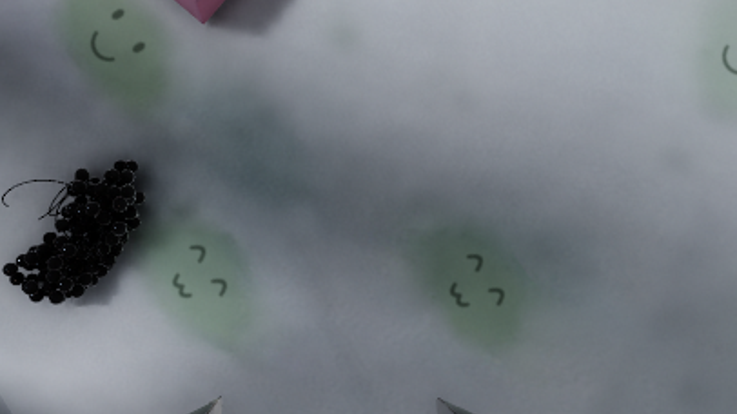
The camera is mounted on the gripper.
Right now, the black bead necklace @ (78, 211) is 12.7 cm from the gripper tips.
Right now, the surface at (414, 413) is 7.2 cm from the gripper tips.
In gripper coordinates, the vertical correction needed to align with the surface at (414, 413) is 2.8 cm down.
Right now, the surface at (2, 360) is 15.6 cm from the gripper tips.
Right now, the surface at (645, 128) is 18.6 cm from the gripper tips.
